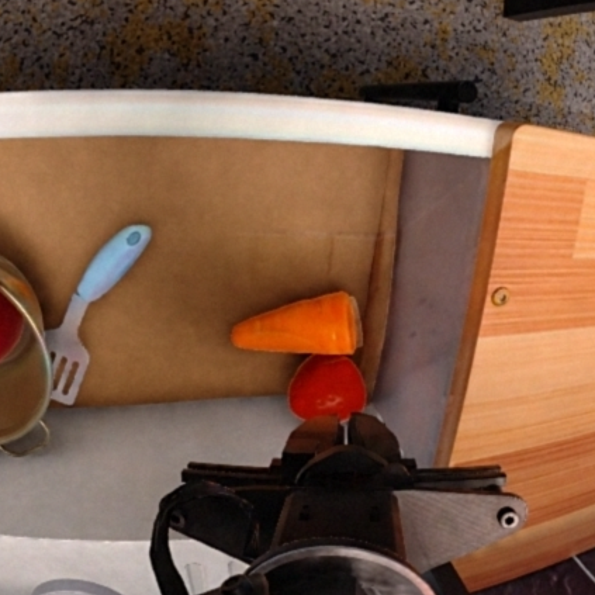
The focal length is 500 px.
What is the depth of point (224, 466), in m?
0.14
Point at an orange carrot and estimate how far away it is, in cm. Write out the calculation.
Pixel: (329, 332)
Edge pixels: (240, 322), (361, 322)
Size in pixels = 361 - 240 = 121 px
True size ≈ 5.9 cm
Distance from the camera = focal length · true size / size in pixels = 500 · 5.9 / 121 = 24.4 cm
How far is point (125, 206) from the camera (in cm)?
20.2
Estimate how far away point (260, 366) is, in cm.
26.1
